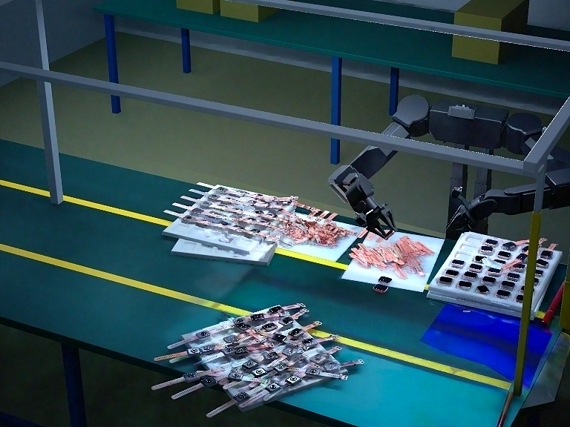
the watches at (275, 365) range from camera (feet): 10.8
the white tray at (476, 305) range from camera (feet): 11.9
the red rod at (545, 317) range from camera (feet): 11.6
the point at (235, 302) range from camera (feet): 12.0
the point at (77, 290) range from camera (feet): 12.2
